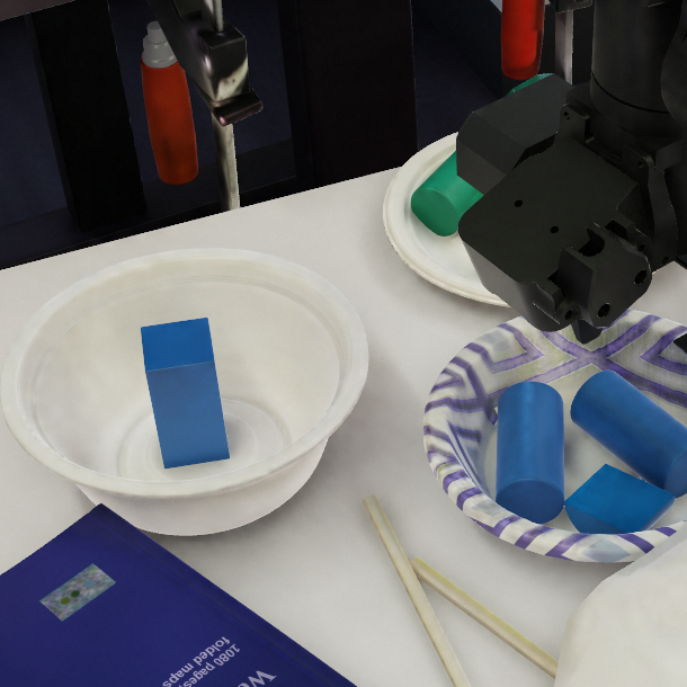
Q1. What's the real length of the blue block at (x=194, y=372), longest dimension? A rough figure will do.
A1. approx. 6 cm

Q2. Edge to edge, how wide is the blue block at (x=194, y=372)? A rough figure will do.
A2. approx. 3 cm

Q3. please estimate depth for the blue block at (x=194, y=372)
A rough figure will do.
A3. approx. 74 cm

Q4. Depth to the blue cylinder at (x=656, y=460), please. A rough figure will do.
A4. approx. 74 cm

